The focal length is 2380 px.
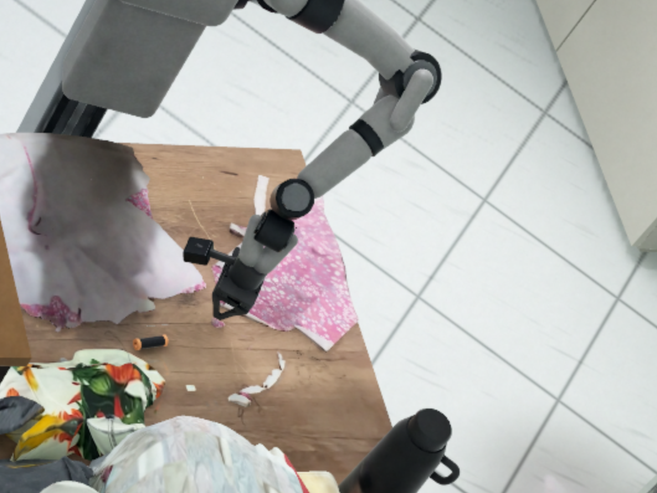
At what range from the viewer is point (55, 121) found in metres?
4.242

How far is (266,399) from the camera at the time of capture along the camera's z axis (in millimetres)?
3982

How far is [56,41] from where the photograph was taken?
5.362 meters

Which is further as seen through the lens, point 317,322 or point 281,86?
point 281,86

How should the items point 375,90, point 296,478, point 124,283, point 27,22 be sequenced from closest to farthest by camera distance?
point 296,478 → point 124,283 → point 27,22 → point 375,90

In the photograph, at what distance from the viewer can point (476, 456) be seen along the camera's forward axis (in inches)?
203.52

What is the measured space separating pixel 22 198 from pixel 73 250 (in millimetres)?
127

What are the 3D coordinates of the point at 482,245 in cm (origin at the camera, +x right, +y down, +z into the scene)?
(35.9, -0.3, 555.7)

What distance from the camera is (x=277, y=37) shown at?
223.38 inches

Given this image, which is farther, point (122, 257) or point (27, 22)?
point (27, 22)

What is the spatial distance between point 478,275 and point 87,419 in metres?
1.916

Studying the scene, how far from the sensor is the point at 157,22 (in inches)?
152.87

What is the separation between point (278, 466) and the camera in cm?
371.9

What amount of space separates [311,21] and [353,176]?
5.750ft

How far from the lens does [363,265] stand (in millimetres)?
5359

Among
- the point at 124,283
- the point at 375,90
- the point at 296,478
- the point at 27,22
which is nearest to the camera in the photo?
the point at 296,478

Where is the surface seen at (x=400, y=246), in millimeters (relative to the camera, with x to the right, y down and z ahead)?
(164, 0, 5443)

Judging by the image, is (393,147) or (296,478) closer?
(296,478)

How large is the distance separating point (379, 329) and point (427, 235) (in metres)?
0.336

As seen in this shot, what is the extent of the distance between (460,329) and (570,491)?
0.444 m

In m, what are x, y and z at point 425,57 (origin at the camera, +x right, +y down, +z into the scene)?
(0.158, -0.307, 3.877)

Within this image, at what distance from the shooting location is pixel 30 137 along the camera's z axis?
409.5 centimetres

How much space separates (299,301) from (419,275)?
130.7cm
